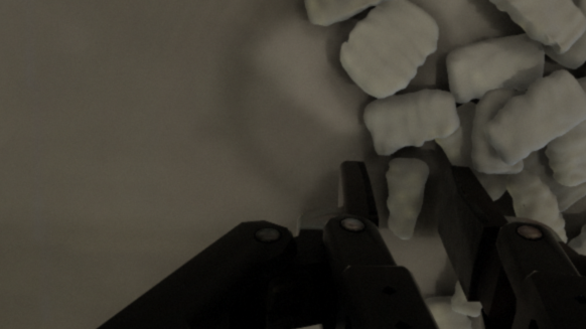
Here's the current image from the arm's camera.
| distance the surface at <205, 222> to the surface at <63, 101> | 0.058 m. |
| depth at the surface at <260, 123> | 0.173 m. |
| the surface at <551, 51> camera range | 0.156 m. |
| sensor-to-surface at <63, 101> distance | 0.172 m. |
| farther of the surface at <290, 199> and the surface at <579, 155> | The surface at <290, 199>. |
